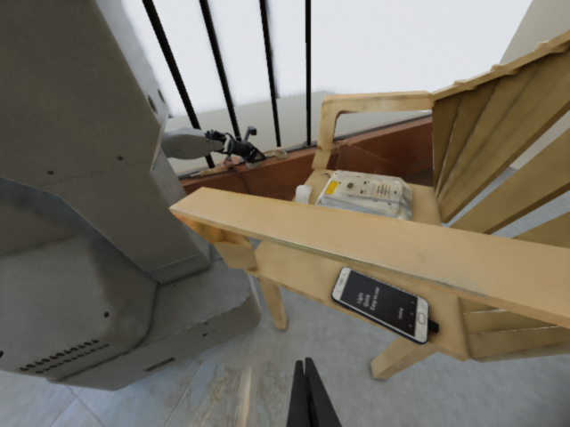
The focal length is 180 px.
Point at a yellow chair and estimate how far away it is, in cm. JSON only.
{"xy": [525, 292], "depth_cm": 8.8}
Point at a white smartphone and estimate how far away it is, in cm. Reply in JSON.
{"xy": [370, 304], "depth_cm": 30.9}
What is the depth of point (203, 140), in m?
0.650
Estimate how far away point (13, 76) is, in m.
0.241
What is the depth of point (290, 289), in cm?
36.3
